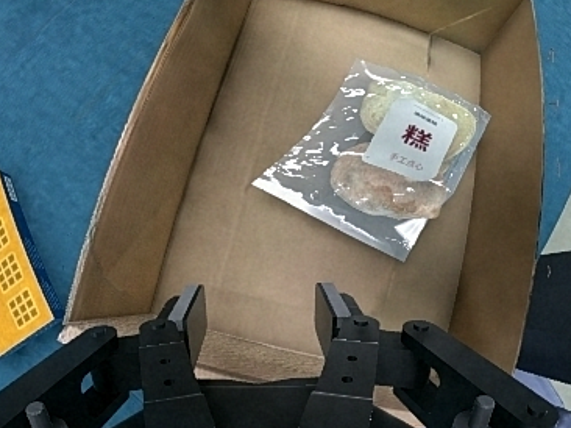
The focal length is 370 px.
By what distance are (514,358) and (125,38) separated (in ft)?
1.472

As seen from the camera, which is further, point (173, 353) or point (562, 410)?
point (562, 410)

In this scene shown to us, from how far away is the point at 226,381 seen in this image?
3.27 inches

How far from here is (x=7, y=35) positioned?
34.1 cm

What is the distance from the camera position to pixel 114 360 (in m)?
0.097

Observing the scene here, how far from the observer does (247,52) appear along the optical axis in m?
0.342

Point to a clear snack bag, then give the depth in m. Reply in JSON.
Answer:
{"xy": [400, 163], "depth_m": 0.282}

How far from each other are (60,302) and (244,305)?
0.172m

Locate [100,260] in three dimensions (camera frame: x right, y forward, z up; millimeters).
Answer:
(-113, 207, -27)

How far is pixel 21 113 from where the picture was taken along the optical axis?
0.321 metres

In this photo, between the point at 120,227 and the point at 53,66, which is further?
the point at 53,66

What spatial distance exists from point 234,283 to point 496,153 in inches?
10.18

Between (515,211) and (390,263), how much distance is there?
0.379ft

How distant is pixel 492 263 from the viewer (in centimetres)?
26.5

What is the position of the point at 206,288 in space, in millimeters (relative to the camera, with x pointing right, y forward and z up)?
(-65, 298, -61)

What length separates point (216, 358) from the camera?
205 mm

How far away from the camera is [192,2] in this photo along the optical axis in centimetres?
23.0
